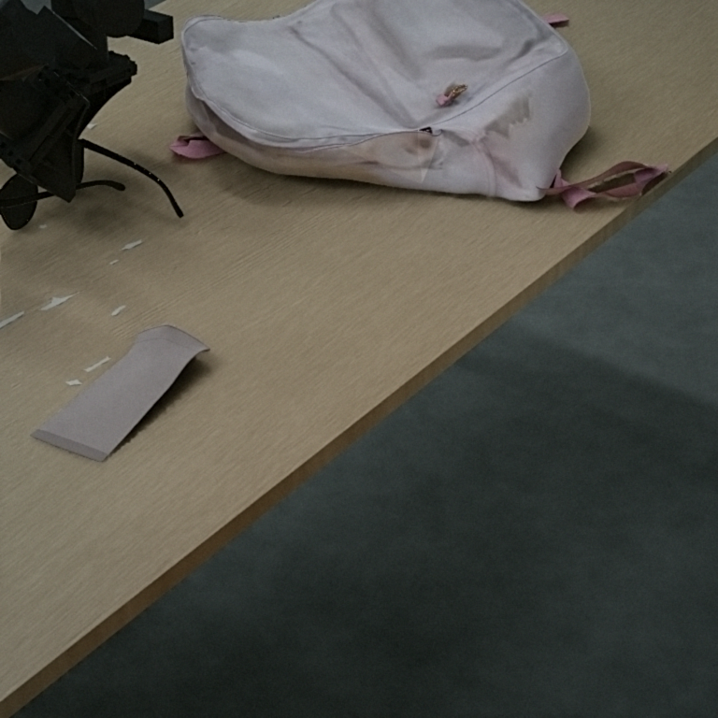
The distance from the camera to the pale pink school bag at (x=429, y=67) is 2.13 meters.
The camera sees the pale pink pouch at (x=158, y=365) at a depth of 1.76 meters.
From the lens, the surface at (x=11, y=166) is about 1.90 meters away.
